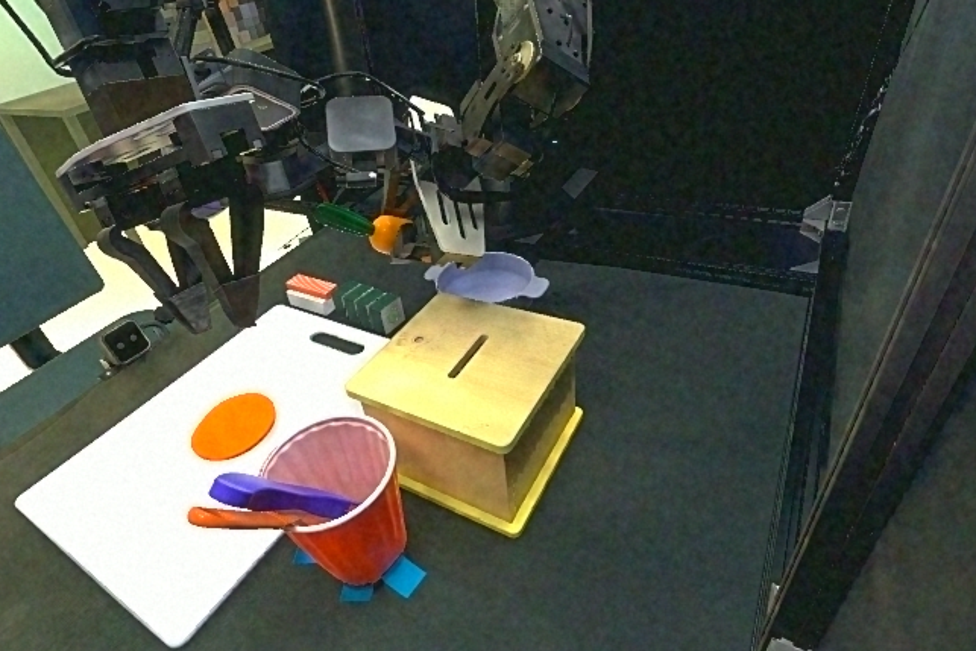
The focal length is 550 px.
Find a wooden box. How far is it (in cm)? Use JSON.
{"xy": [472, 416], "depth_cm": 39.7}
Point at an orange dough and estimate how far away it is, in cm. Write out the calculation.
Position in the image: (254, 419)
Endpoints: (203, 458), (266, 396)
Span in the image = √((266 − 203)² + (458 − 396)²) = 88 px
Physical span ≈ 8.9 cm
Depth = focal length × physical span ÷ span in the image = 550 × 8.9 ÷ 88 = 55.6 cm
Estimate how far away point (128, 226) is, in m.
0.320
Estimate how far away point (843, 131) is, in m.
0.678
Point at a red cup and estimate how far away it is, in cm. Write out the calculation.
Position in the image: (357, 448)
Endpoints: (315, 418), (359, 600)
Span in the image = √((359 − 315)² + (600 − 418)²) = 187 px
Physical span ≈ 14.1 cm
Depth = focal length × physical span ÷ span in the image = 550 × 14.1 ÷ 187 = 41.5 cm
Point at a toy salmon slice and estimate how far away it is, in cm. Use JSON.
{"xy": [299, 281], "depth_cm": 75.0}
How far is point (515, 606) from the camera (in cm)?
39.2
